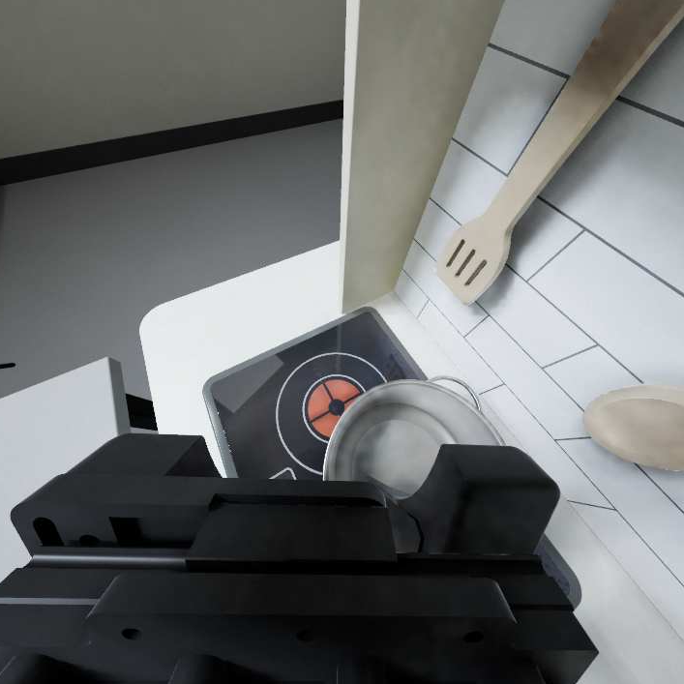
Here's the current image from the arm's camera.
distance camera the wooden spoon seen at <676, 413>
Use cm. Reply in plain English.
Looks like 9.1 centimeters.

Checking: how far is the wooden slotted spatula seen at <580, 102> from my camera right now in cm? Reply in plain English.
Around 7.7 centimeters.

From this vantage point, how far off is the surface at <475, 32> in cm? Reply in plain English.
It's roughly 10.2 centimeters from the lens.

How far is the wooden spoon seen at <676, 413> away from the wooden slotted spatula seen at <580, 102> in cm? Reply in plain English.
That's roughly 12.6 centimeters.

how far apart the surface at <118, 272> and the surface at <475, 32>
Use cm. Reply in plain English.
Around 134.2 centimeters, point to point.

